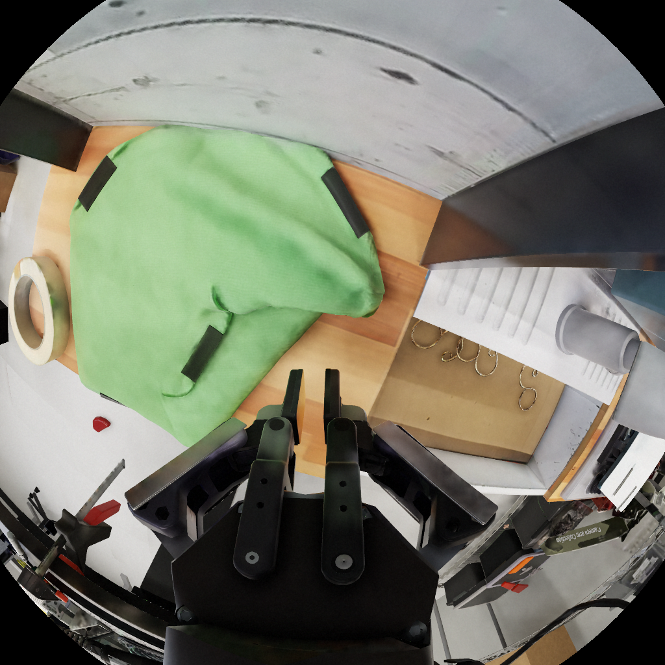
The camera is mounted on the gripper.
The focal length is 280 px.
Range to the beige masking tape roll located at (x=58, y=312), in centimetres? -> 16.9
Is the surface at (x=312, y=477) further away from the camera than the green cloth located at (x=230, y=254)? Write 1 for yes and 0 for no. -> 1
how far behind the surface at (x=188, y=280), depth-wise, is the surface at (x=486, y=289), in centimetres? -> 2.8
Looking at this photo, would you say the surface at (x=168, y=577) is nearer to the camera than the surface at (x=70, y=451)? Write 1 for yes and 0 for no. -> 1
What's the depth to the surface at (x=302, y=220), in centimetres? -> 16.0
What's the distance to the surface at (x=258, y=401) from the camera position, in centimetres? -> 20.8
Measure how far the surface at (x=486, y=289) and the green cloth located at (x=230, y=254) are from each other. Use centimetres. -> 18.2
